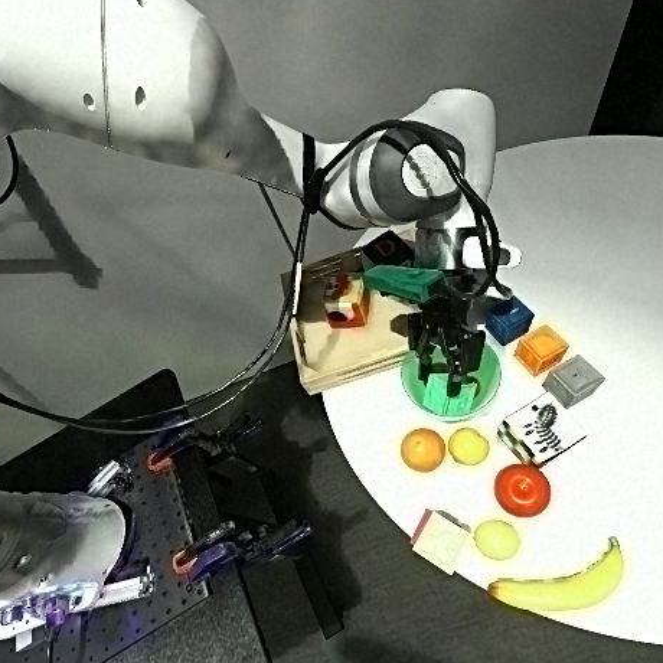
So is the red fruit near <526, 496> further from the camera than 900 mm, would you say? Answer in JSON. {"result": false}
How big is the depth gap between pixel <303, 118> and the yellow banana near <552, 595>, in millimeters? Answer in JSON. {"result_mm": 620}
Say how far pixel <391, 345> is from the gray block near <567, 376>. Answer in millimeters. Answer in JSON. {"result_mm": 302}
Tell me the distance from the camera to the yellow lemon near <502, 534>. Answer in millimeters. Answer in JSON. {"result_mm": 401}
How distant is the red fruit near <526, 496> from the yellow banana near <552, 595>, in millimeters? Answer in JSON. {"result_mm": 123}
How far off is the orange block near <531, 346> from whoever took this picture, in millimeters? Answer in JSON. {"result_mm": 558}
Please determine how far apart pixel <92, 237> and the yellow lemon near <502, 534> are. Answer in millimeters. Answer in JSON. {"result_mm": 1174}
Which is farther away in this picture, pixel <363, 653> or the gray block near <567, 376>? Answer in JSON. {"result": "pixel <363, 653>"}
